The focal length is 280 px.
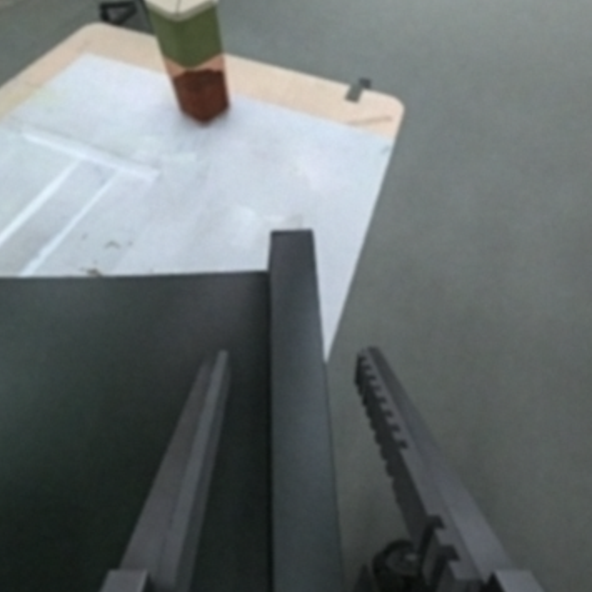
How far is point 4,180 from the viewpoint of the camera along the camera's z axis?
290mm

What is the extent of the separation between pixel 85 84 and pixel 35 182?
0.190 meters

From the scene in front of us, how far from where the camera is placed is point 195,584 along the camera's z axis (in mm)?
89

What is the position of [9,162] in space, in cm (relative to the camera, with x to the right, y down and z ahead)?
(-35.9, -16.8, 29.9)

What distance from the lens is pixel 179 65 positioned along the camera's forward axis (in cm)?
27.1

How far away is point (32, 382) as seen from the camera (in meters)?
0.099

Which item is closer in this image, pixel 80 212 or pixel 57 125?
pixel 80 212

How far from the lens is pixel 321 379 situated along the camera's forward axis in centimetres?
7.8

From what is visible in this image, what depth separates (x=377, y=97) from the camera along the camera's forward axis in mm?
414

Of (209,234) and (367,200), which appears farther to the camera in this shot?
(367,200)

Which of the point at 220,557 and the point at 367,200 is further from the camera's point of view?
the point at 367,200

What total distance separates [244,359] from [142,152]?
0.345 m

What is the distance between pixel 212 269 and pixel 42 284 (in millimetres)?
171

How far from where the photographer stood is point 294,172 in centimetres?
32.8

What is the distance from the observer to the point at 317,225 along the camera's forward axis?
1.003 ft

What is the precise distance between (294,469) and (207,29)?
0.381 metres

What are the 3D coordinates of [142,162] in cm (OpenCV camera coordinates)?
(-19.4, -17.0, 31.5)
